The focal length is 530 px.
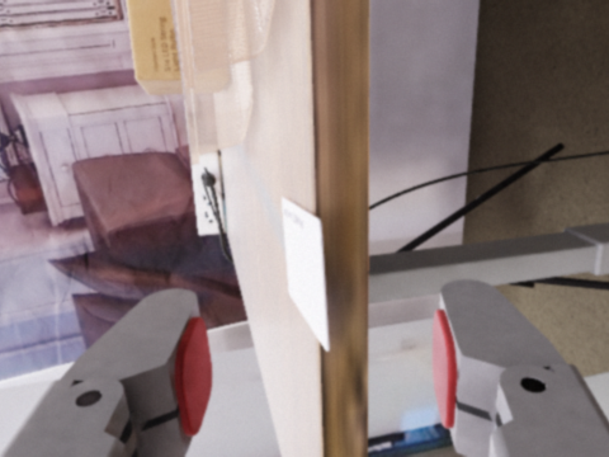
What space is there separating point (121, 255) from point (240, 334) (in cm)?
94.9

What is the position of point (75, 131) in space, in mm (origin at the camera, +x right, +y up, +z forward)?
(-365, 155, 877)

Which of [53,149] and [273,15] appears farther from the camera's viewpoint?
[53,149]

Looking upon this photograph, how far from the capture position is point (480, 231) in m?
1.758

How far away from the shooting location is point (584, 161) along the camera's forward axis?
1240mm

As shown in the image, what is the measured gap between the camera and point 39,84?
845 millimetres

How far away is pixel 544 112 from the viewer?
136.5 centimetres

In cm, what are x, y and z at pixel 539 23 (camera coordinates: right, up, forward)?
(61.8, 53.8, 135.0)

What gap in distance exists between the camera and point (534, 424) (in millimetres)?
113

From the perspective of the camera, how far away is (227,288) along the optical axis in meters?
1.010

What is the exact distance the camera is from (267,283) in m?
0.412

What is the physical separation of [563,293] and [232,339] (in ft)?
3.528

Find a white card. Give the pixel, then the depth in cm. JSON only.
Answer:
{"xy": [302, 244], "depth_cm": 23.8}

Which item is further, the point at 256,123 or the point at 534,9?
the point at 534,9

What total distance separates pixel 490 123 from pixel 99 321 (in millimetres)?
1257

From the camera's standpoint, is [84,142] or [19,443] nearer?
[19,443]

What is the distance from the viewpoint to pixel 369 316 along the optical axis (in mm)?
1922

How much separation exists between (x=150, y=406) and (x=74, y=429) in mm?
27
